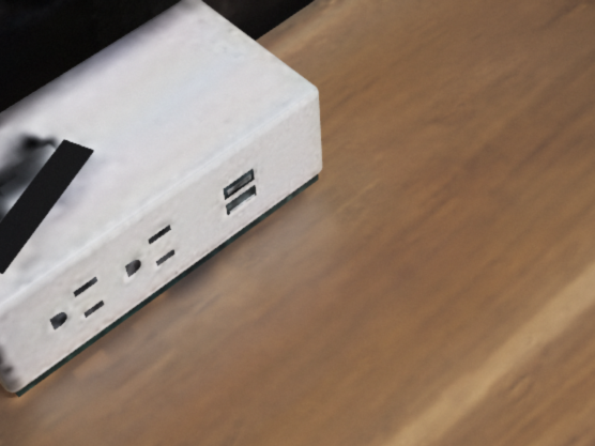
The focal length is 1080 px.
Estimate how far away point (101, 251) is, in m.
0.340
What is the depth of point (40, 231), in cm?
34.0
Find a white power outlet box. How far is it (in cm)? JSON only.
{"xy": [110, 202], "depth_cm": 34.5}
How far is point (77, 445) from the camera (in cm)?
35.1
